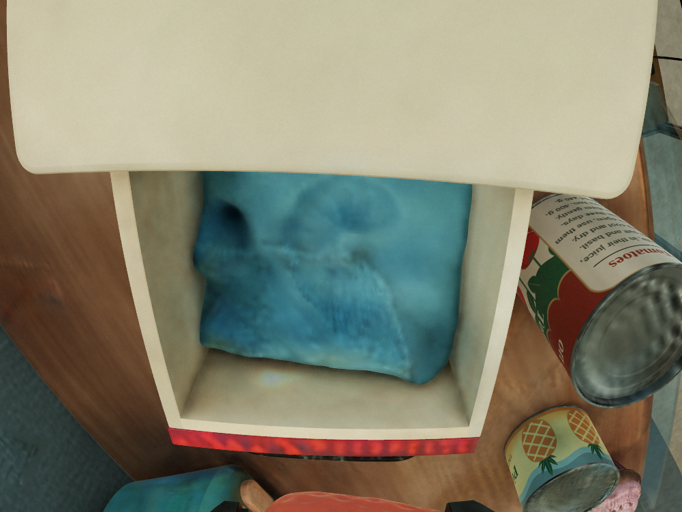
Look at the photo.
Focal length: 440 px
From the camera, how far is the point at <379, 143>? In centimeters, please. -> About 8.5 cm.
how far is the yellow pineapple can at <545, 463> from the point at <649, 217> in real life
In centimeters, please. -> 15.1 cm or so.
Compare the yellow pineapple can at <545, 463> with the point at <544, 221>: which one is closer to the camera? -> It looks like the point at <544, 221> is nearer.
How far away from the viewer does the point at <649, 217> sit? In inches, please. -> 7.7 in from the camera.
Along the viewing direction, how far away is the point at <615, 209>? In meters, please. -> The point at <615, 209> sits about 0.194 m away.
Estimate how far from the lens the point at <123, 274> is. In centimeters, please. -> The camera is 21.3 cm from the point at <123, 274>.
